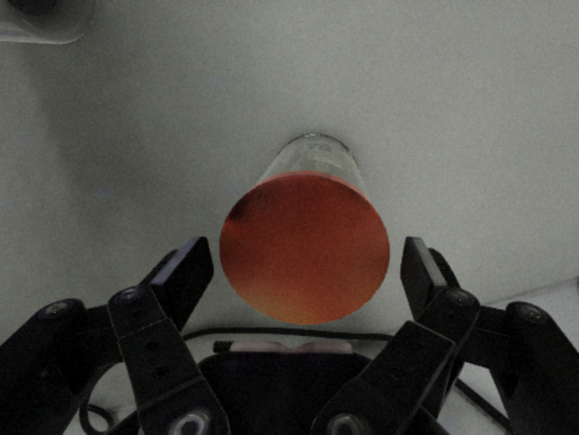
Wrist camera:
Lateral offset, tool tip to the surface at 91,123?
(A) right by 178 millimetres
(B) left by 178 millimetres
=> B
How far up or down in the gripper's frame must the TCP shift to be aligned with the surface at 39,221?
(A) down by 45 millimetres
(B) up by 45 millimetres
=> A
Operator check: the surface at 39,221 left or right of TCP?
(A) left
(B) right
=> A
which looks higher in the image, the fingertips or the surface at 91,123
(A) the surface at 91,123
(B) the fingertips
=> A
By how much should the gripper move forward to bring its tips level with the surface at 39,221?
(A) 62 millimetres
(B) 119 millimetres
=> B
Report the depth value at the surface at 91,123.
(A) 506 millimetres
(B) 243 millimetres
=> B
